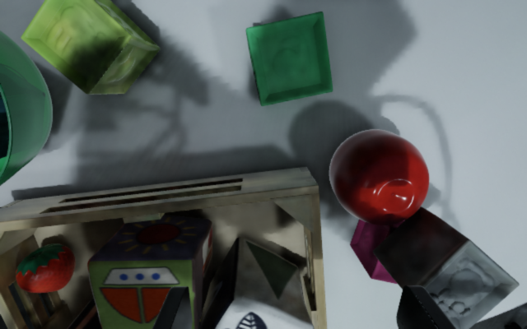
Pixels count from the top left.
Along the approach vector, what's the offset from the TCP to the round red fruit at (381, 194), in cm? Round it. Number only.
8
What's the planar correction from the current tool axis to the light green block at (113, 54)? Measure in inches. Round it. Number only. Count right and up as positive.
[-5, 4]
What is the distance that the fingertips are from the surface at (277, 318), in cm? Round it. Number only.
11
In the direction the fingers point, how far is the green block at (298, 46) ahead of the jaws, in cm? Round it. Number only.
10
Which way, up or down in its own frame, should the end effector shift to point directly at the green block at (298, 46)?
up
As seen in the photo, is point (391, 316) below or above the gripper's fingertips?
below
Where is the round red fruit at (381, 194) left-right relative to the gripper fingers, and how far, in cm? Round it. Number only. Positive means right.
7
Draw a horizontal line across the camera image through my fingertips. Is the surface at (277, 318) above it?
no
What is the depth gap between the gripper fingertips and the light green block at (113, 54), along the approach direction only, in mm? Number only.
97
